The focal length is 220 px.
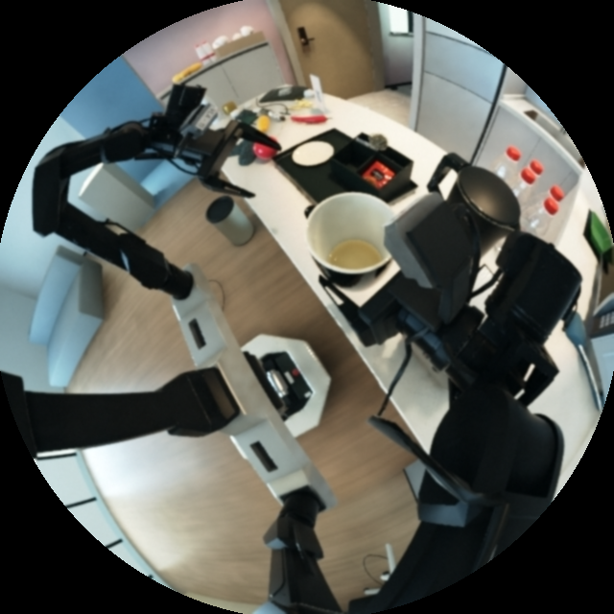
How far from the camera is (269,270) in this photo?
1.358 meters

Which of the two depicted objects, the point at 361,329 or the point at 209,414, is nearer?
the point at 361,329

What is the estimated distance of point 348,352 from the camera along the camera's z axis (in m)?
1.138

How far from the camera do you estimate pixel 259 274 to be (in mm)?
1365

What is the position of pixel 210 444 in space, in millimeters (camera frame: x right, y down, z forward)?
(-661, 944, 1169)

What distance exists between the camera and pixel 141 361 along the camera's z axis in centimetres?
145.5

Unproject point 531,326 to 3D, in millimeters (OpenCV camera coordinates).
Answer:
(131, 12, 77)

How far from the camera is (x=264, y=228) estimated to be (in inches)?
56.99

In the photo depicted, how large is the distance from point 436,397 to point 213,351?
1.750ft

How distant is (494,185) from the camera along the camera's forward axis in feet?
0.685

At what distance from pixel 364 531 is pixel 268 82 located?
133.16 inches

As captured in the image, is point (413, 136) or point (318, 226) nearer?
point (318, 226)

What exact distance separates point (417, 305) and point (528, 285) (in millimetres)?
82

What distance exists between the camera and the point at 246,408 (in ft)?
1.459

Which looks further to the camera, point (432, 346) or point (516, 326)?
point (432, 346)

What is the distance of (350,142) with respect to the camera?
0.412m

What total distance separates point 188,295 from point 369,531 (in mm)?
1679
